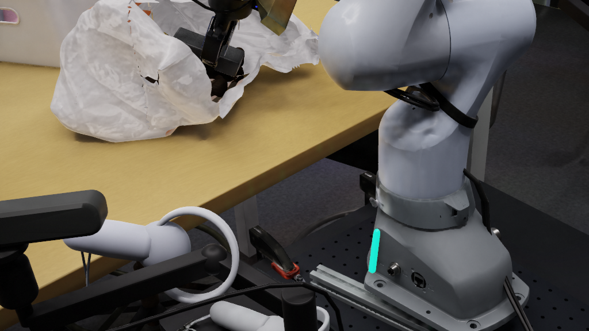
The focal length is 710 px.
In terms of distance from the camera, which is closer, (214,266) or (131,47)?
(214,266)

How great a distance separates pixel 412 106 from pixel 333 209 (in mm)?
1792

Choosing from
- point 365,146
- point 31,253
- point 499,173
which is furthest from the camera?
point 499,173

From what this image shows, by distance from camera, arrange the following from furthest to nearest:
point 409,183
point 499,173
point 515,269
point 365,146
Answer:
point 499,173
point 365,146
point 515,269
point 409,183

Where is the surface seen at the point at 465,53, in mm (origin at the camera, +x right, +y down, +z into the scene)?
(187, -122, 777)

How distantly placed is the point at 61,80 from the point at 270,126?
1.120ft

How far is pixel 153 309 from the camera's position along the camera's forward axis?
205.6 cm

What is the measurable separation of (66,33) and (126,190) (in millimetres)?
494

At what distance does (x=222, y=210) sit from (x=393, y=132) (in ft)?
0.987

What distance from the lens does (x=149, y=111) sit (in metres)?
1.136

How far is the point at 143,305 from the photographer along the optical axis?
6.767ft

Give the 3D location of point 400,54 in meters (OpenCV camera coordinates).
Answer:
(0.112, -0.118, 0.753)

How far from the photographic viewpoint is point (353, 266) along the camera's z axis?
3.455 ft

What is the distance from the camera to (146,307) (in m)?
2.060

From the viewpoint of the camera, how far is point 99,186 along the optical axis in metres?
1.047

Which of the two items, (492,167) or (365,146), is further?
(492,167)

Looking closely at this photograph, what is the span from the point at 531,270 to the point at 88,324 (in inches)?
61.95

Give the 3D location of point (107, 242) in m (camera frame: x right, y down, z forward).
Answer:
(-0.176, 0.072, 0.669)

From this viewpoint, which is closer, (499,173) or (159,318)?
(159,318)

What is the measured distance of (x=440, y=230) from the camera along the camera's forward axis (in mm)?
875

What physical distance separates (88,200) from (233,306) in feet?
1.428

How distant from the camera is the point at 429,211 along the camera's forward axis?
2.846 feet

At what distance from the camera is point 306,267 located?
3.469 feet
